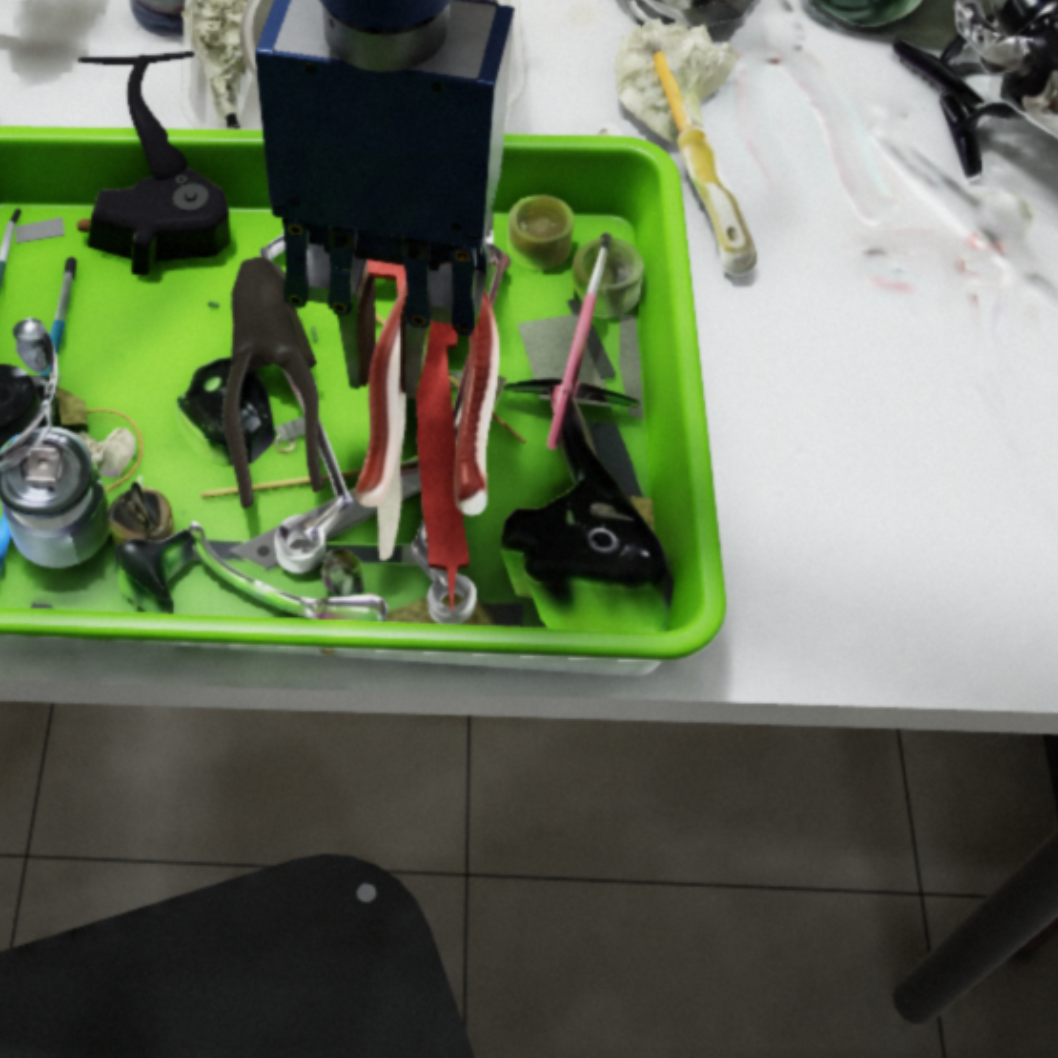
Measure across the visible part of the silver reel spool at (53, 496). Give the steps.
Real size ≈ 4.6 cm
Opposite edges: (4, 514), (102, 479)
Size in the image = √((102 − 4)² + (514 − 479)²) = 104 px
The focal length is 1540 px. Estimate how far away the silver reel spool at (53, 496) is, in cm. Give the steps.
Distance from the camera = focal length × real size ÷ size in the image = 1540 × 4.6 ÷ 104 = 68.1 cm
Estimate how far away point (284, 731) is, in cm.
145.5
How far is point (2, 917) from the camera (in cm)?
136.9
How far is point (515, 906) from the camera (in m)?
1.360
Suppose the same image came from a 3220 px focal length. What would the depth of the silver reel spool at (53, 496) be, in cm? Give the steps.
Distance from the camera = focal length × real size ÷ size in the image = 3220 × 4.6 ÷ 104 = 142.4 cm
